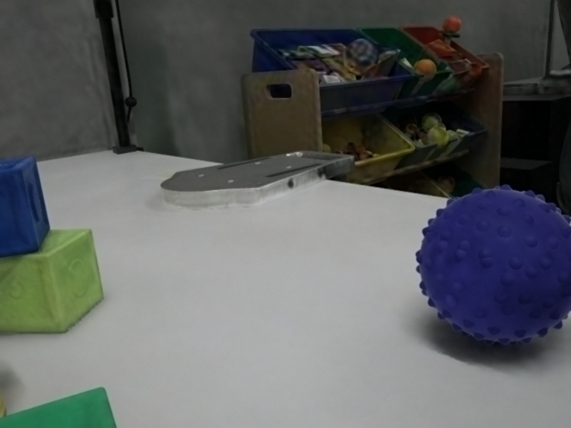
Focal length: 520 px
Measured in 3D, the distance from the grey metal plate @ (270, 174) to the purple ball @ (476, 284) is 448 mm.
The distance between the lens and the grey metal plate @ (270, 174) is 673 mm.
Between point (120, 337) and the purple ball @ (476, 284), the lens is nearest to the purple ball @ (476, 284).
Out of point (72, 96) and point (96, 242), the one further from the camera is point (72, 96).
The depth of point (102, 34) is 1074 mm.
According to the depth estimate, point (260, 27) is 1570 mm from the camera.
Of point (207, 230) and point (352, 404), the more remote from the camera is point (207, 230).
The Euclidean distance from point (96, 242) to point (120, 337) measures 219 mm.
